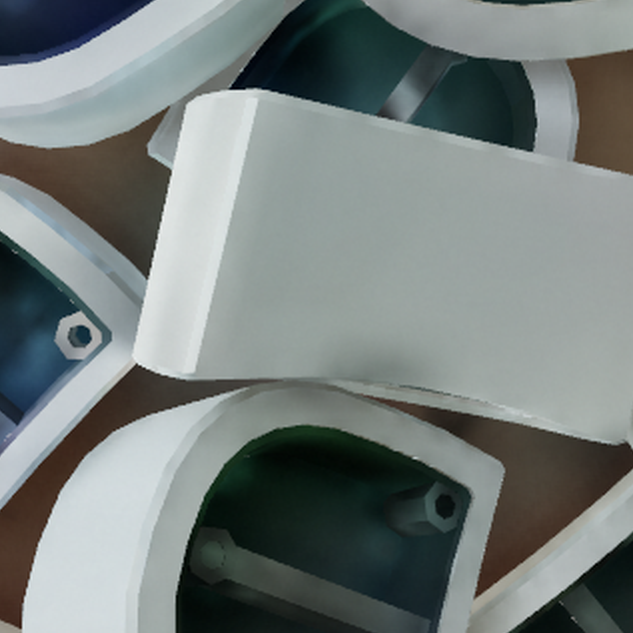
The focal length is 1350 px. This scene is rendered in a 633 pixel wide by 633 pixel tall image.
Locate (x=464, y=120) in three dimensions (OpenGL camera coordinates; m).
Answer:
(0.019, 0.025, -0.172)

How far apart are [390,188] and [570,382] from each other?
0.088 ft

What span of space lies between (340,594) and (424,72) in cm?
6.3

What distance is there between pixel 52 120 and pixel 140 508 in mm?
42

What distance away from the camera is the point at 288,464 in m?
0.16

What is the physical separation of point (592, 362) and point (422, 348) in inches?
0.70

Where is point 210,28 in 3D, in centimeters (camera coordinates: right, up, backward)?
(-1.1, 3.0, -14.0)

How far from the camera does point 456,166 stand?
124 mm

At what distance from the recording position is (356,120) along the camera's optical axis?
0.394 ft

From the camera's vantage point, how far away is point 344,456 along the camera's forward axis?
0.16 metres

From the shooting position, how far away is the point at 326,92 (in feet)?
0.57

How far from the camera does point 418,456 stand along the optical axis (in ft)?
0.51

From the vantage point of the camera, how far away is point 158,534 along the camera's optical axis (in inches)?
5.41

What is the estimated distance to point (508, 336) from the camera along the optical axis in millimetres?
129

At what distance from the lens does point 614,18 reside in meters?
0.15

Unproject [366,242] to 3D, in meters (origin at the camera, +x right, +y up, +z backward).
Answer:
(0.005, 0.007, -0.123)
